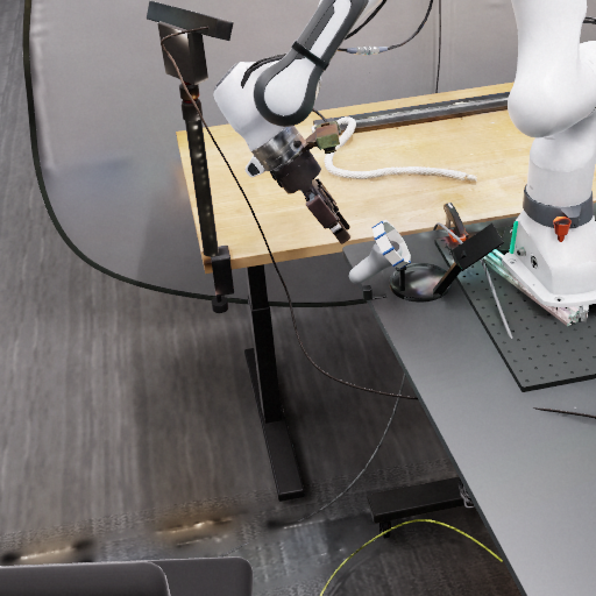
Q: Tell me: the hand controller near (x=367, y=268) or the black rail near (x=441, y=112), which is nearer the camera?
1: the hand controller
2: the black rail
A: 1: the hand controller
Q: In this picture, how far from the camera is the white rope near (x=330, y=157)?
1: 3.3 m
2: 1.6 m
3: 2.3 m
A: 3: 2.3 m
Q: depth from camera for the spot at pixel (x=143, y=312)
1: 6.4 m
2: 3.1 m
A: 2: 3.1 m
